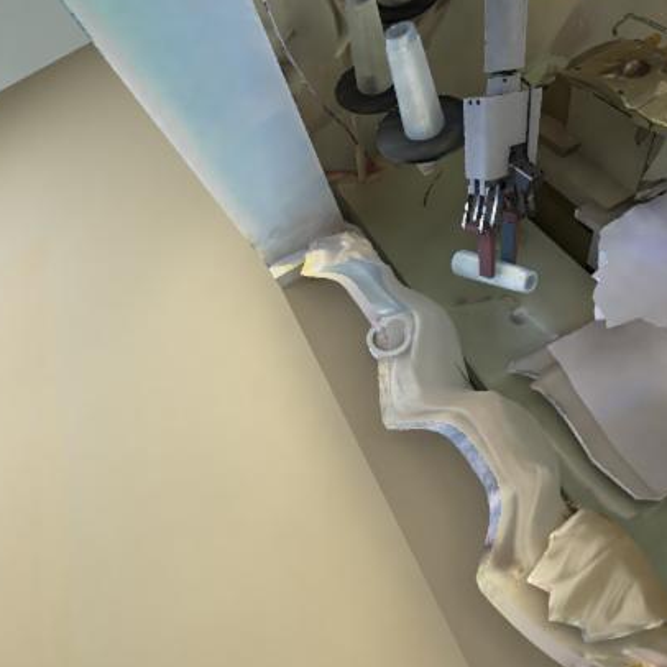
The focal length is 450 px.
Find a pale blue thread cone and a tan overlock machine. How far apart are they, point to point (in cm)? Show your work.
Pale blue thread cone: at (505, 270), depth: about 56.1 cm
Tan overlock machine: at (592, 143), depth: about 62.7 cm
Difference across the image: about 23.7 cm
Depth difference = 62.7 - 56.1 = 6.6 cm
Total distance = sqrt(difference across the image^2 + depth difference^2) = sqrt(23.7^2 + 6.6^2) = 24.6 cm
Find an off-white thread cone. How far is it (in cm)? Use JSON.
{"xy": [375, 79], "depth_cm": 60.6}
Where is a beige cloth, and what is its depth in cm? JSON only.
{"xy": [602, 559], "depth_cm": 37.0}
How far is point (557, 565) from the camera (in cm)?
37.5
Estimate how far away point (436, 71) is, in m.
0.878
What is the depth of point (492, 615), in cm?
40.7
